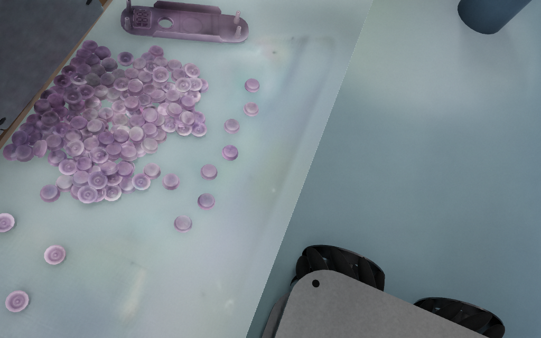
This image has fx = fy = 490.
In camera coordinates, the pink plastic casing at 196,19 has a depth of 377 millimeters.
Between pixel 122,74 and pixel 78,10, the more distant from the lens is pixel 122,74.
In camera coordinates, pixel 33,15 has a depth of 190 millimeters.
